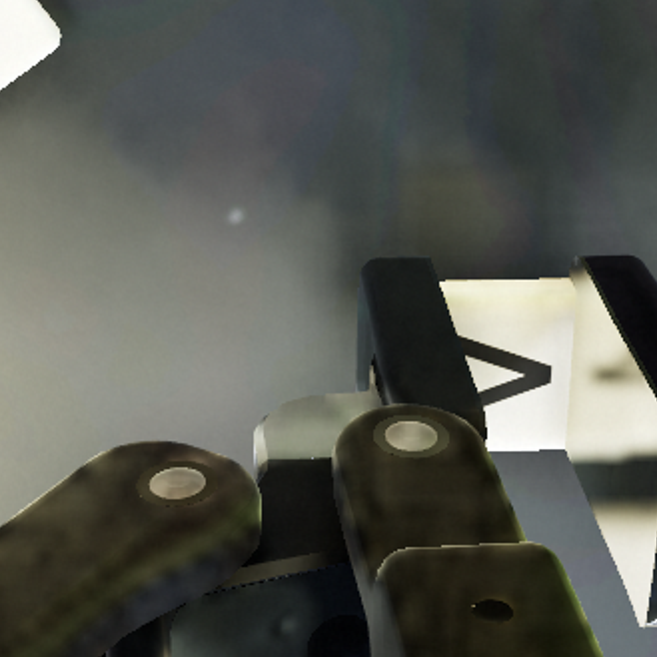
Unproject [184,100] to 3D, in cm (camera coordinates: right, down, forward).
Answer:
(-1.6, -2.5, 17.7)

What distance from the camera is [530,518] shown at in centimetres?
20.3

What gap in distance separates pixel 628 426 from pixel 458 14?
0.166 ft

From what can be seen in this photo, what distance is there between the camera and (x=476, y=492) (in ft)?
0.39

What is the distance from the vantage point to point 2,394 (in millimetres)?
189

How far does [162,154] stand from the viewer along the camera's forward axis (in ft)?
0.59

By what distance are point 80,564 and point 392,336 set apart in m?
0.05

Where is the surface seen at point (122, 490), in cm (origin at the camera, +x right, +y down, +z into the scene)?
(-1.5, 1.2, 12.0)

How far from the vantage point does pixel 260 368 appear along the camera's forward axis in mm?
191

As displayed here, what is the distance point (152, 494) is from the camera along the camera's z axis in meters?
0.12

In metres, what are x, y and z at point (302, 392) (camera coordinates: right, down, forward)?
(-0.003, 0.007, 0.193)

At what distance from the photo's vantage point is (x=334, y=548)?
0.404 feet

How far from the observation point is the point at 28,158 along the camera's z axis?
17.8 cm

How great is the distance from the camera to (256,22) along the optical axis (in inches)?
6.84
